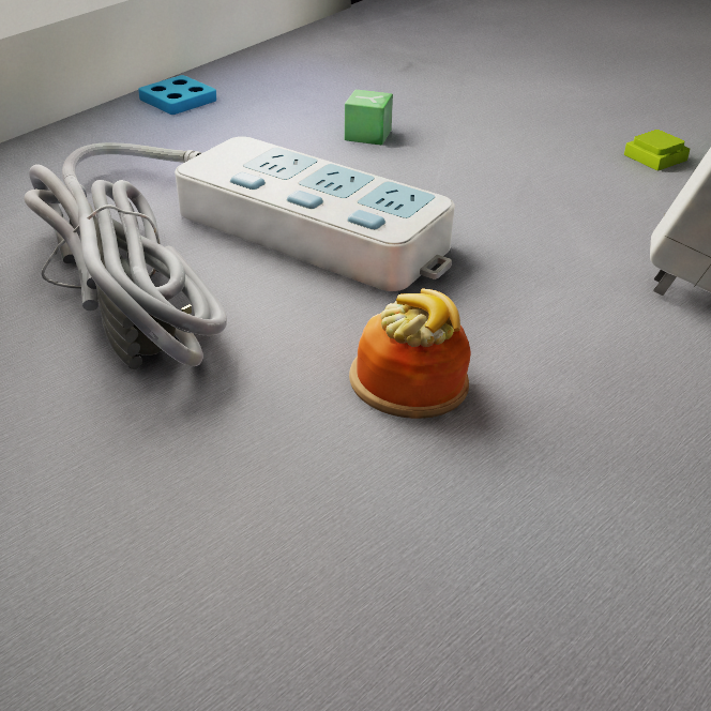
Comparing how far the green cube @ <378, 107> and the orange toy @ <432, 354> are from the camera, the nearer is the orange toy.
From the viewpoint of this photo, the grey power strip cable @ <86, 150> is 61.2 cm away.
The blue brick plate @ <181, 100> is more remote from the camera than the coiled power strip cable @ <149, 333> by 29.0 cm.
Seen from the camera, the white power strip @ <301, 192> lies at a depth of 54.2 cm.
